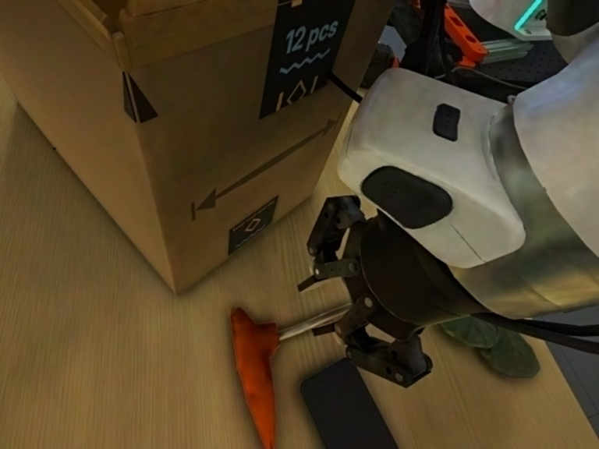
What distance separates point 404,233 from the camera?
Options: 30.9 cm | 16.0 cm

16.0 cm

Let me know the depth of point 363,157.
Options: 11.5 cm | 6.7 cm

11.5 cm

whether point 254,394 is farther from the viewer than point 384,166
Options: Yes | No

Yes

